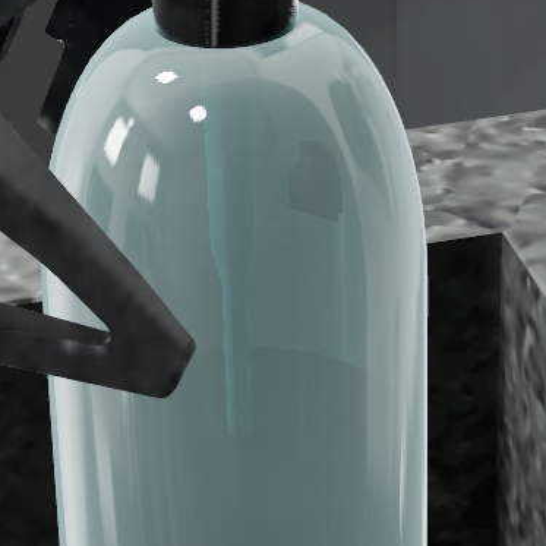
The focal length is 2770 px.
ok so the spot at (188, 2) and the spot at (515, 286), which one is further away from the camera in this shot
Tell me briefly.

I'd go with the spot at (515, 286).

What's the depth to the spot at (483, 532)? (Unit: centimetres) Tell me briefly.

It's 81.8 cm away.

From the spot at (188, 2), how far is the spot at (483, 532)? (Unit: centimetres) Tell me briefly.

My estimate is 33.2 cm.

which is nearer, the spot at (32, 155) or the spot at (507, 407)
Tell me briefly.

The nearer one is the spot at (32, 155).

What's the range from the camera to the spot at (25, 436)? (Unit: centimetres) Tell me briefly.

75.9 cm from the camera.

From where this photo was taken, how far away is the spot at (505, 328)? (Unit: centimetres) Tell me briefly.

It's roughly 77.8 cm from the lens.

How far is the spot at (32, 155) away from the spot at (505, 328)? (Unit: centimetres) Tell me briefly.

Just about 28.7 cm.

